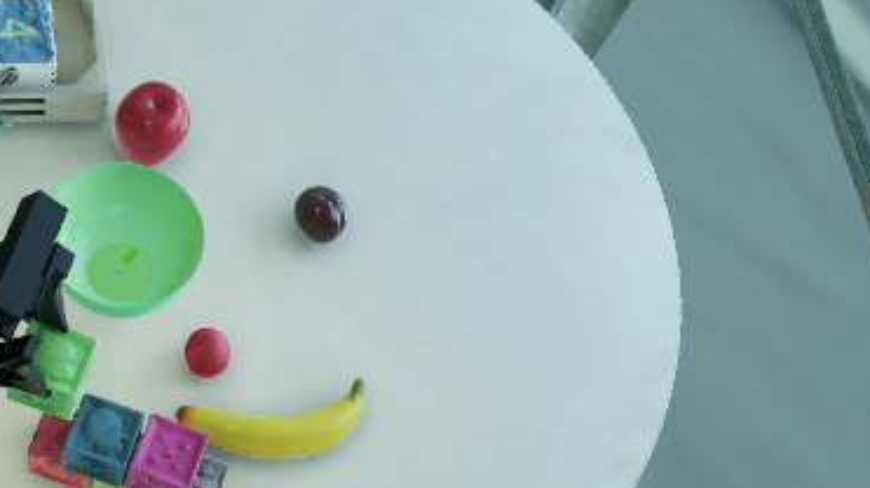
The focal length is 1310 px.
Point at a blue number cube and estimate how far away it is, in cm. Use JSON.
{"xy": [10, 55], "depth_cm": 126.5}
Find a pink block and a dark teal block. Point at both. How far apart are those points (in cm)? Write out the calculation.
Pink block: at (160, 446), depth ≈ 111.5 cm
Dark teal block: at (92, 453), depth ≈ 109.9 cm
Gap across the image ≈ 5.6 cm
Depth gap = 111.5 - 109.9 = 1.6 cm
Straight-line distance = √(gap across the image² + depth gap²) = √(5.6² + 1.6²) = 5.8 cm
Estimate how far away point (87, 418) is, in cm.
110.9
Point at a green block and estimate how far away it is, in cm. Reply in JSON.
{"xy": [64, 378], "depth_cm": 101.6}
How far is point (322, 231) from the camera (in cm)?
130.0
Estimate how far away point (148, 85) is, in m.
1.288
